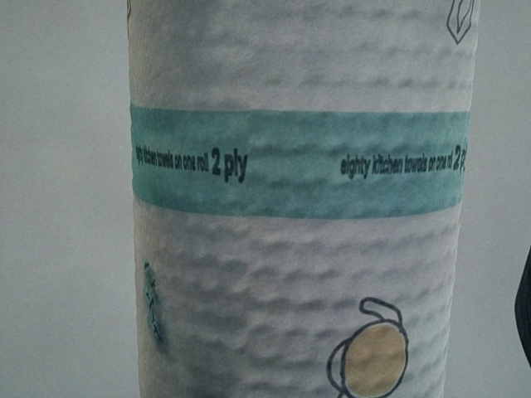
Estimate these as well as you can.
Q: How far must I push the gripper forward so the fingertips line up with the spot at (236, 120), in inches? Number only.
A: 0.5
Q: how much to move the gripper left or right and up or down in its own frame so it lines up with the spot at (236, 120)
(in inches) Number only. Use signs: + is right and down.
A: (-0.1, -0.9)
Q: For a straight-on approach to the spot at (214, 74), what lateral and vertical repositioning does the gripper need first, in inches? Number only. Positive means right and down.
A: (-0.3, -1.2)
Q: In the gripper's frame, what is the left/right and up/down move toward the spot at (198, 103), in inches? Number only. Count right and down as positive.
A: (-0.4, -1.0)
